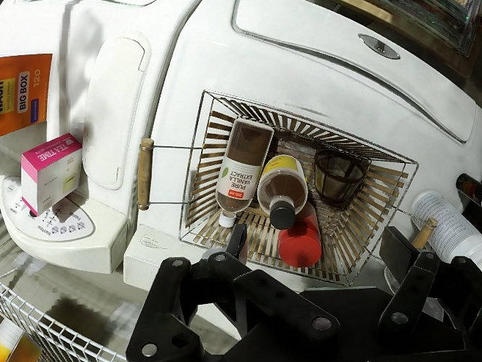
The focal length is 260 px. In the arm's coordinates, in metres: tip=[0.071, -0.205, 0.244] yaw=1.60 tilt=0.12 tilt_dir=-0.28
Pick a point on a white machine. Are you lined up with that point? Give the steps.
White machine: pixel (283, 10)
Where the gripper would land: (297, 138)
Offset right in the image ≈ -0.026 m
Offset up in the image ≈ 0.237 m
Image right, in the arm's axes = (cos(yaw), sin(yaw)) = (cos(1.60), sin(1.60)) = (-0.029, 1.000)
Image up, in the arm's axes = (-sin(yaw), cos(yaw)) = (-1.000, -0.029)
Move = offset right * image right + offset up * image up = -0.026 * (-0.029, 1.000) + 0.237 * (-1.000, -0.029) = (-0.236, -0.033) m
Goal = tip + move = (0.071, -0.205) + (-0.236, -0.033) = (-0.165, -0.238) m
Length of the move = sqrt((-0.236)^2 + (-0.033)^2) = 0.238 m
Lined up (within 0.02 m)? 0.238 >= 0.02, so no
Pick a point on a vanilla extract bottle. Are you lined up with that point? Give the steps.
Vanilla extract bottle: pixel (231, 198)
Where the gripper would land: (297, 138)
Offset right in the image ≈ -0.103 m
Offset up in the image ≈ -0.084 m
Image right, in the arm's axes = (cos(yaw), sin(yaw)) = (cos(1.60), sin(1.60)) = (-0.029, 1.000)
Image up, in the arm's axes = (-sin(yaw), cos(yaw)) = (-1.000, -0.029)
Move = offset right * image right + offset up * image up = -0.103 * (-0.029, 1.000) + (-0.084) * (-1.000, -0.029) = (0.087, -0.101) m
Goal = tip + move = (0.071, -0.205) + (0.087, -0.101) = (0.158, -0.306) m
Length of the move = sqrt(0.087^2 + (-0.101)^2) = 0.133 m
Lined up (within 0.02 m)? 0.133 >= 0.02, so no
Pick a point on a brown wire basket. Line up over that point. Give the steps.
Brown wire basket: pixel (420, 243)
Where the gripper would land: (297, 138)
Offset right in the image ≈ 0.201 m
Offset up in the image ≈ -0.124 m
Image right, in the arm's axes = (cos(yaw), sin(yaw)) = (cos(1.60), sin(1.60)) = (-0.029, 1.000)
Image up, in the arm's axes = (-sin(yaw), cos(yaw)) = (-1.000, -0.029)
Move = offset right * image right + offset up * image up = 0.201 * (-0.029, 1.000) + (-0.124) * (-1.000, -0.029) = (0.118, 0.205) m
Goal = tip + move = (0.071, -0.205) + (0.118, 0.205) = (0.189, 0.000) m
Length of the move = sqrt(0.118^2 + 0.205^2) = 0.237 m
Lined up already (within 0.02 m)? 0.237 >= 0.02, so no
